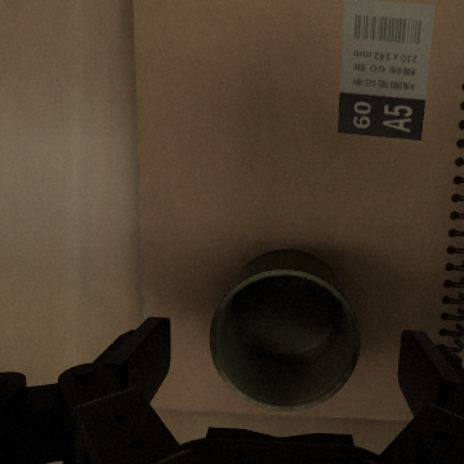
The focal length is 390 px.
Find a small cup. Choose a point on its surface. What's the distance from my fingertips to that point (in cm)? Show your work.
Where the fingertips would meet: at (285, 341), depth: about 15.1 cm
Small cup: at (288, 315), depth: about 18.0 cm
Forward = object depth - fingertip depth = 18.0 - 15.1 = 2.9 cm
Right of the fingertips: about 0.1 cm
Down from the fingertips: about -0.4 cm
Straight-line distance = sqrt(forward^2 + right^2 + down^2) = sqrt(2.9^2 + 0.1^2 + (-0.4)^2) = 2.9 cm
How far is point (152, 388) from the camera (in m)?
0.128
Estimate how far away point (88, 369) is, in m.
0.099
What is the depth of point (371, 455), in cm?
7.8
